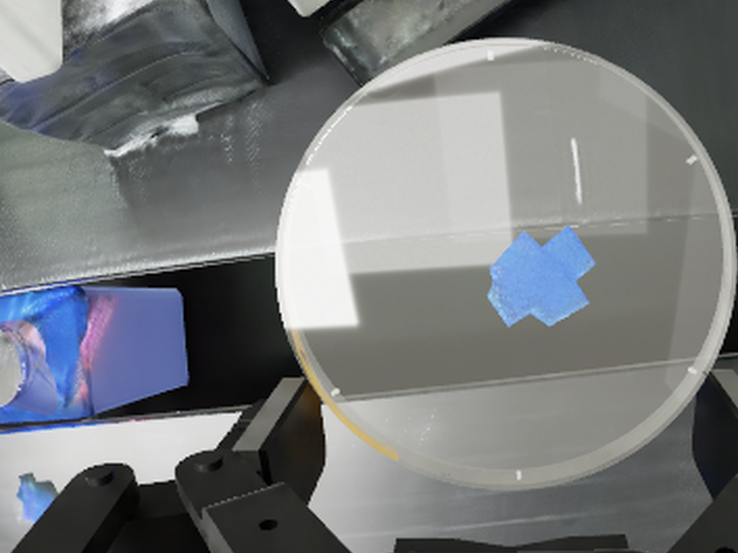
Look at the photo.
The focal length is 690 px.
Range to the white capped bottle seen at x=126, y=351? It's roughly 0.382m from the lens.
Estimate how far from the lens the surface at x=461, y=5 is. Its depth is about 0.273m.
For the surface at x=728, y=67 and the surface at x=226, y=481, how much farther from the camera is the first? 0.171m.
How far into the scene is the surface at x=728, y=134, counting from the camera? I'd estimate 0.275m.
